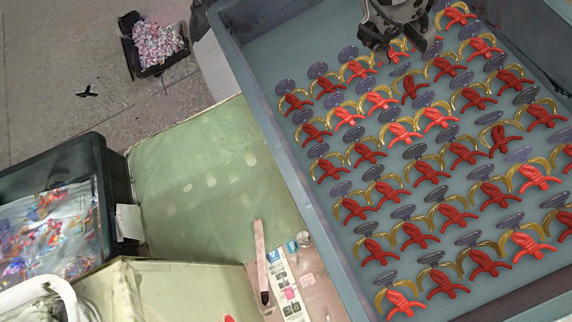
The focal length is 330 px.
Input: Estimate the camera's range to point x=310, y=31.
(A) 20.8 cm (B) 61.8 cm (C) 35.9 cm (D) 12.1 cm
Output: B
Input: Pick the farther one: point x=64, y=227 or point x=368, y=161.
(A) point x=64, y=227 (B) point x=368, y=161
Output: A
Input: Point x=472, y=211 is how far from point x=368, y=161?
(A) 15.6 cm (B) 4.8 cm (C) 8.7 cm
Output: A
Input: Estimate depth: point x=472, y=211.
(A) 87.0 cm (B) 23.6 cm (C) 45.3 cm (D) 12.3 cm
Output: C
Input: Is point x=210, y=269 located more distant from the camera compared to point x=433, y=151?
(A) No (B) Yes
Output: A
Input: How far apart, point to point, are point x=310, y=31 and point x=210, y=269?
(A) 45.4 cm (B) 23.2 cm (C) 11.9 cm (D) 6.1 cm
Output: A
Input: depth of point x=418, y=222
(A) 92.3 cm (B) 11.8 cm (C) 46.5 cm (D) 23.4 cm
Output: C
